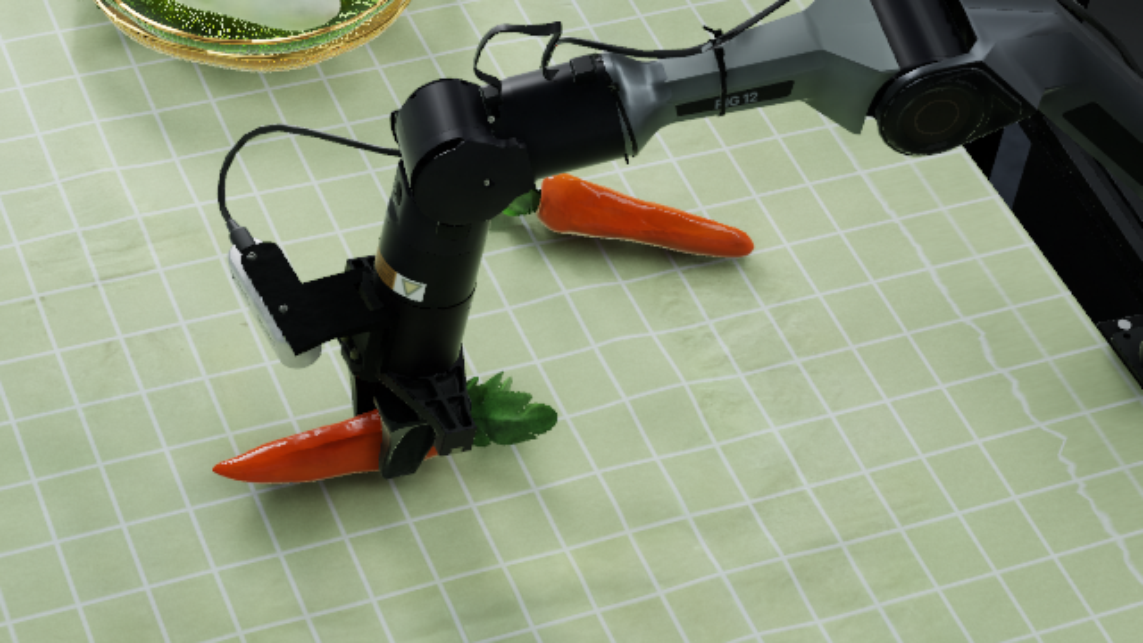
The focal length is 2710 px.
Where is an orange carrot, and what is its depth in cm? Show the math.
Pixel: (359, 445)
Opposite edges: (293, 434), (308, 482)
Size in the image = √((308 - 293)² + (482 - 434)²) = 50 px
Real size ≈ 2.9 cm
Depth = focal length × real size / size in the image = 2710 × 2.9 / 50 = 157.2 cm
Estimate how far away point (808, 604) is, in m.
1.565
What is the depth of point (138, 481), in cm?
157.9
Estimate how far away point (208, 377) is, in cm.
164.0
